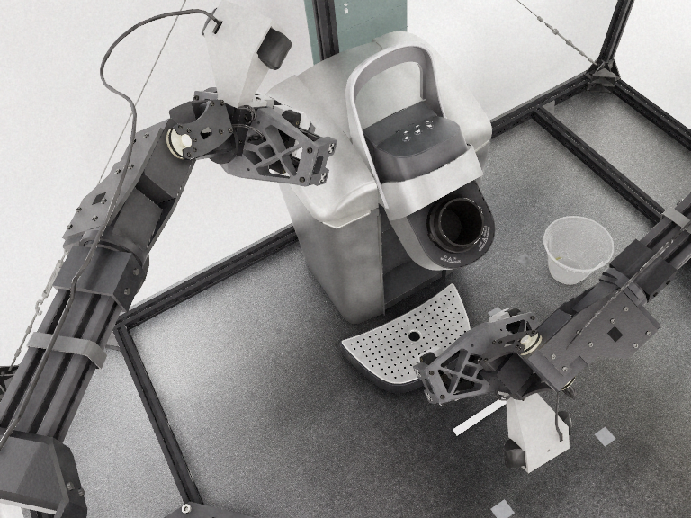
Could you check if the clear plastic cup at x=584, y=254 is closer to the camera than 46 centimeters? Write 1 for yes and 0 for no.
=> 0
Estimate the camera's range to the surface at x=448, y=356. Measure in centimeters. Leave out the unit.
=> 66.1
Say the depth of the surface at x=540, y=429. Measure in centimeters. Leave out the unit.
=> 63.3
Let me know the depth of the surface at x=341, y=110. Measure in centimeters. Leave out the unit.
=> 69.4
Camera distance of the surface at x=210, y=343 in centimeters? Leave out the unit.
=> 91.8
dist the clear plastic cup at x=584, y=254 to the surface at x=448, y=356 in centimeters? Leave out the unit.
=> 38.9
Roughly how far is the surface at x=210, y=343 from the surface at x=480, y=173 in the actual scene in centimeters? Leave out the unit.
=> 49.4
Find the distance between the surface at x=480, y=173 and the camera. Measure in centimeters. Leave out the unit.
=> 64.4
